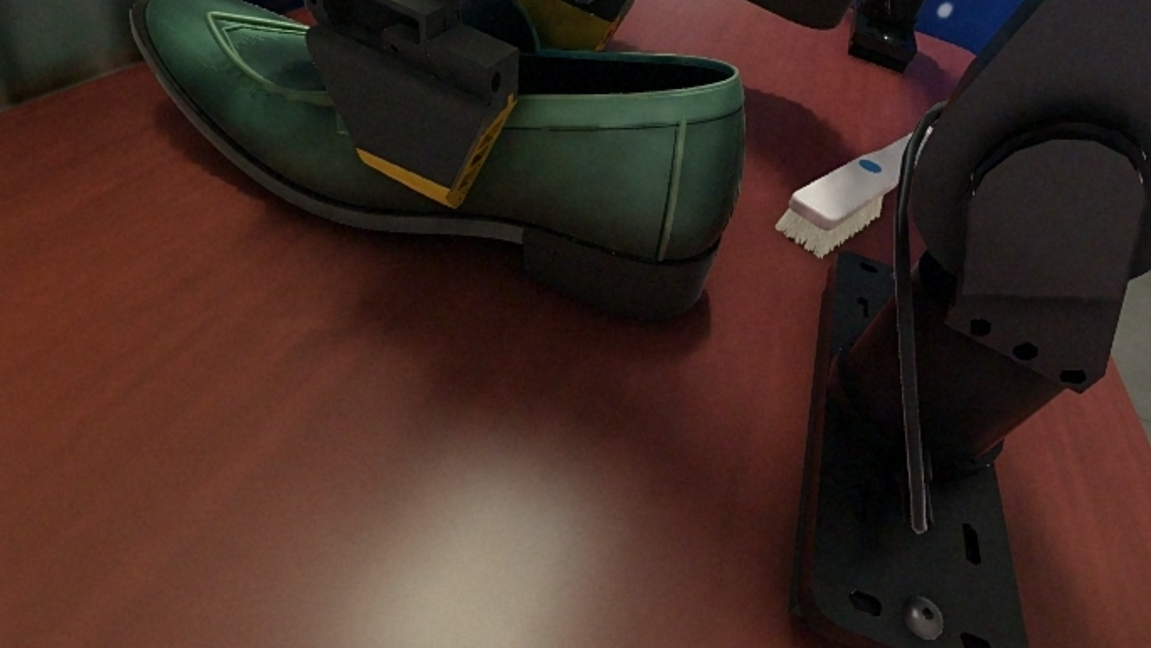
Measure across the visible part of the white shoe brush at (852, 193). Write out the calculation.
True size ≈ 4.0 cm
Edge pixels: (836, 170), (870, 220)
Size in pixels = √((870 - 836)² + (220 - 170)²) = 60 px
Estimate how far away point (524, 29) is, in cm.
24.7
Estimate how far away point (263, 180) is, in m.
0.249
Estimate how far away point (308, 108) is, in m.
0.226
